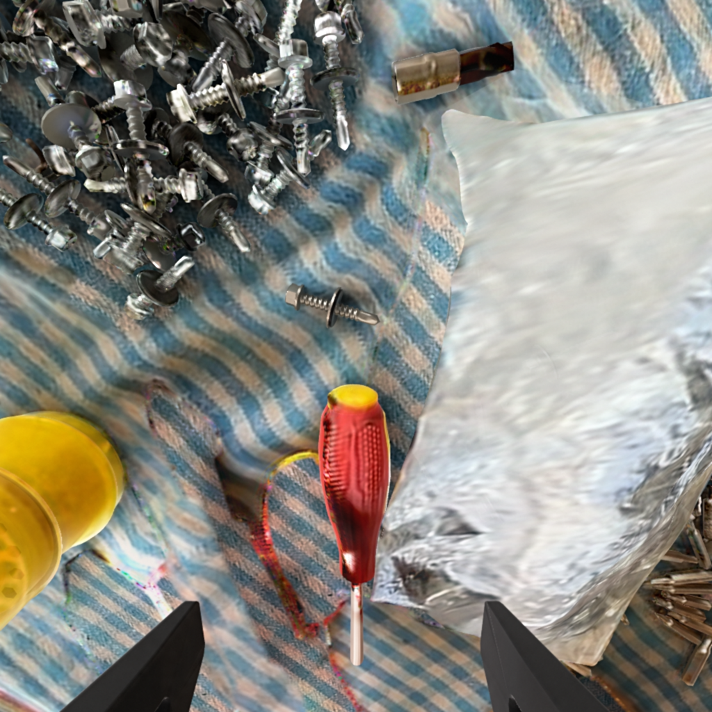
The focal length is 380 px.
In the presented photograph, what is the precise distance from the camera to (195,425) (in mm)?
142

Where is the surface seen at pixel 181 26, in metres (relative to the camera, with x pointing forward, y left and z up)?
(0.098, 0.045, 0.086)

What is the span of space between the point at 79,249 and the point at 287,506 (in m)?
0.118

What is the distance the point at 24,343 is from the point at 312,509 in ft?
0.401

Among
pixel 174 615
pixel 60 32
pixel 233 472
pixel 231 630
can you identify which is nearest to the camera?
pixel 174 615

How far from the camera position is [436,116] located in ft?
0.373

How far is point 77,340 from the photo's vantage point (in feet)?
0.439

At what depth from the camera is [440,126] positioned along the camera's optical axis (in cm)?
11.4

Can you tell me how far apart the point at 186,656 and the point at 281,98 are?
0.132 m

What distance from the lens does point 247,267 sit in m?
0.125

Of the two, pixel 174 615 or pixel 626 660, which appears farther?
pixel 626 660

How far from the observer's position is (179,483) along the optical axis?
0.487 ft

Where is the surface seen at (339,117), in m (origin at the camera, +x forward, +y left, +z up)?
(0.106, 0.005, 0.067)

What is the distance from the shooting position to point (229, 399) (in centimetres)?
13.9

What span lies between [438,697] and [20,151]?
10.91 inches

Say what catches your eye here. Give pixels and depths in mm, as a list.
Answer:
- yellow container (95,487): 130 mm
- silver screw (291,297): 120 mm
- roofing screw (332,24): 97 mm

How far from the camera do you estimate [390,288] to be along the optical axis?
12.6 centimetres

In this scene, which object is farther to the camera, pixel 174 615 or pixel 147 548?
pixel 147 548
